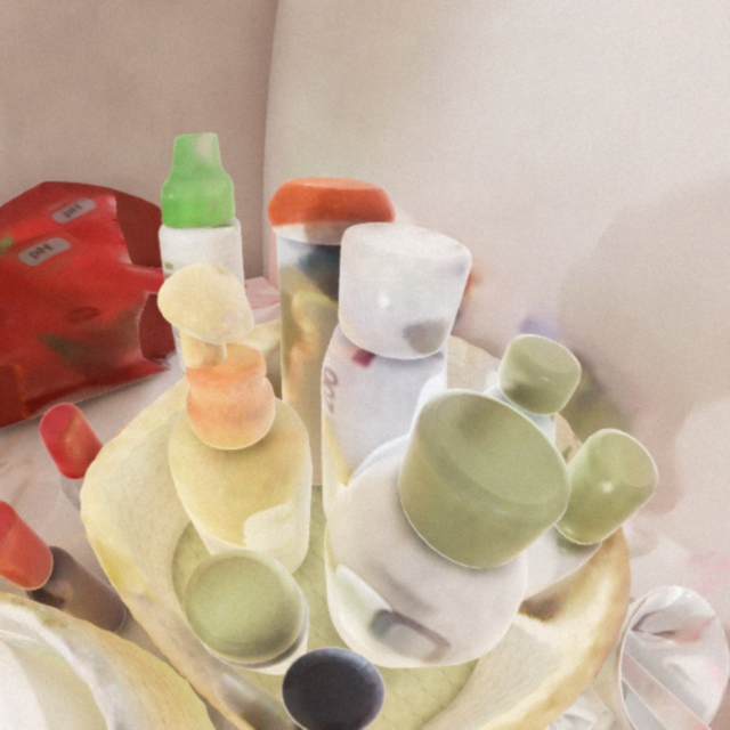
Q1. From the camera's point of view, is the surface at (305, 184) or the surface at (325, 432) farther away?
A1. The surface at (325, 432)

Q2. From the camera's point of view, is the small jar @ (245, 592) or the surface at (50, 288) farther away?
A2. The surface at (50, 288)

Q3. From the camera's point of view, is the surface at (396, 564) or the surface at (298, 326) farther away?
A3. The surface at (298, 326)

Q4. Check whether the distance from the camera to the surface at (237, 284) is below 100 mm. Write 1 for yes and 0 for no.
A4. 1

Q5. The surface at (47, 441) is how far from the camera?
A5. Approximately 91 mm

Q6. Checking: how far is the small jar @ (245, 592) from the surface at (396, 564)?
A6. Approximately 35 mm

